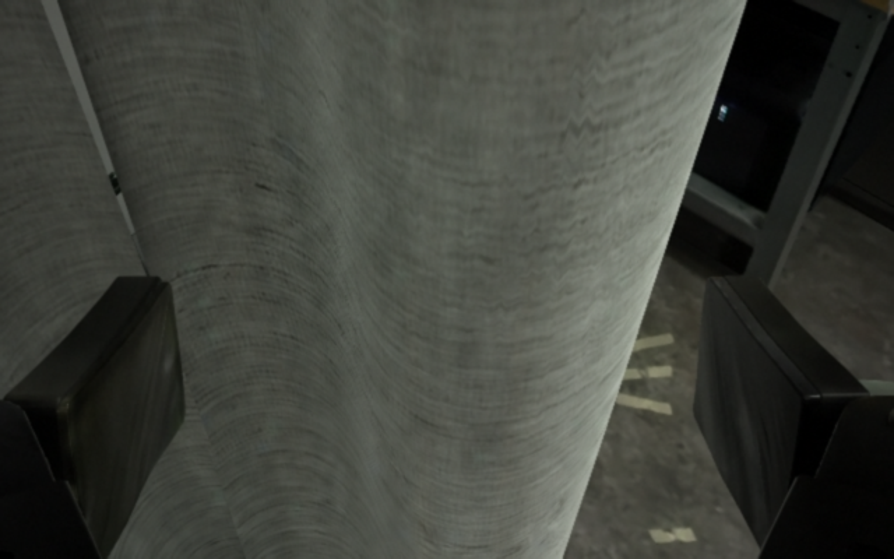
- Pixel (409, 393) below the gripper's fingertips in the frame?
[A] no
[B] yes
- [B] yes
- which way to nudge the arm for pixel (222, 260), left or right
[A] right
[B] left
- [B] left
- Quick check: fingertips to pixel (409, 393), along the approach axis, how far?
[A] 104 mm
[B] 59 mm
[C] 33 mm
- [B] 59 mm
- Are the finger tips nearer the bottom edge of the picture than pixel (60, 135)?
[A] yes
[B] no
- [A] yes
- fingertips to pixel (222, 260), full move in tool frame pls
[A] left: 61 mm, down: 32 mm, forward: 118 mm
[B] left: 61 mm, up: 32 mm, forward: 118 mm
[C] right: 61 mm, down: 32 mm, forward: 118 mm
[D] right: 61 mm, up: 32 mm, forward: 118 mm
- [A] left: 61 mm, down: 32 mm, forward: 118 mm
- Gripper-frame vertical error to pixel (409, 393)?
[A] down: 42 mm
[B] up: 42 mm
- [A] down: 42 mm
